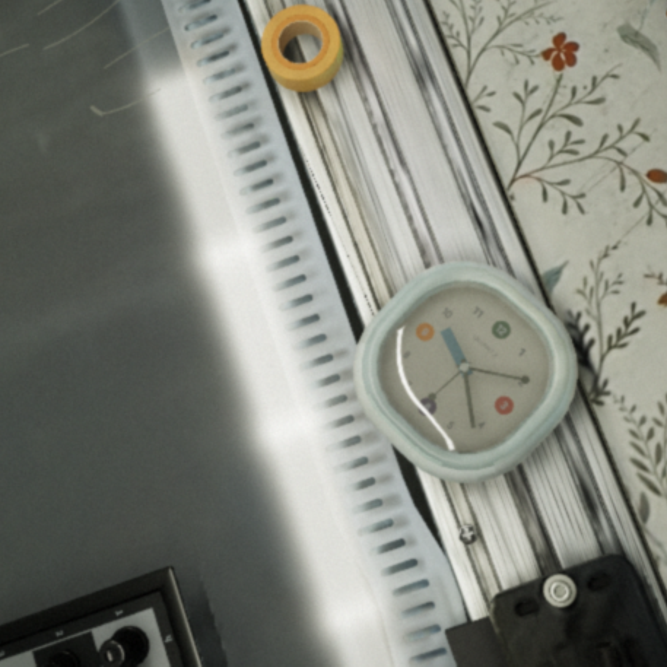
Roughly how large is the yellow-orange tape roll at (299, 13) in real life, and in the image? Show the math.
Physical span ≈ 4.4 cm
Opposite edges: (288, 7), (316, 88)
Span in pixels = √((316 - 288)² + (88 - 7)²) = 86 px
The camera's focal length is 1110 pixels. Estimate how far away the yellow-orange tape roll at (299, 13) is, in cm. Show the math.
Distance from the camera = focal length · physical span / span in pixels = 1110 · 4.4 / 86 = 56.8 cm
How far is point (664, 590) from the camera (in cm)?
52.5
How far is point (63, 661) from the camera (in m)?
0.53
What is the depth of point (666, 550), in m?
0.52
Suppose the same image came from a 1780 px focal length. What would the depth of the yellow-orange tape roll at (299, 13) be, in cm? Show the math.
Distance from the camera = focal length · physical span / span in pixels = 1780 · 4.4 / 86 = 91.1 cm
